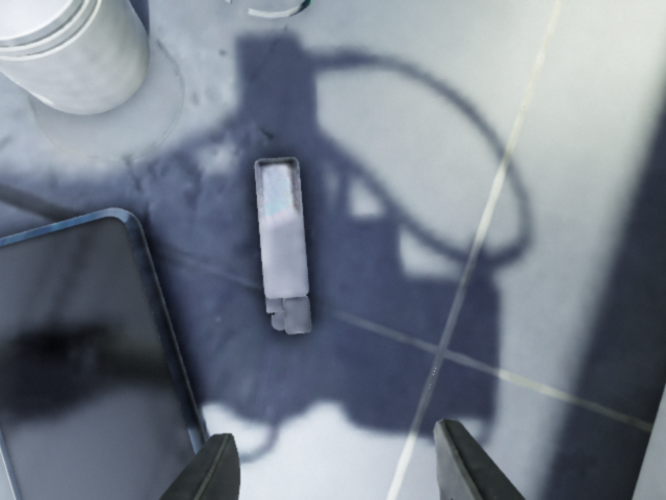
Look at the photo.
1. Work out whether the surface at 568,324 or the silver lighter near 277,269 is the more distant one.
the surface at 568,324
2. I need the actual distance from the silver lighter near 277,269 to the thin curved strip near 306,3, not the on-screen one.
approximately 12.6 cm
3. Need depth of the thin curved strip near 306,3 from the camera.
approximately 19.0 cm
4. What's the z-distance of the surface at 548,148 from the camera?
approximately 20.5 cm
5. Estimate depth: the surface at 651,332.
approximately 20.8 cm
6. Less than 10 cm between the lens and the surface at 577,419?
no
7. Can you tell how far the surface at 611,473 is from the camera?
approximately 20.2 cm
8. Compute the norm of the vector from the surface at 577,419 to the surface at 611,473.
approximately 3.2 cm
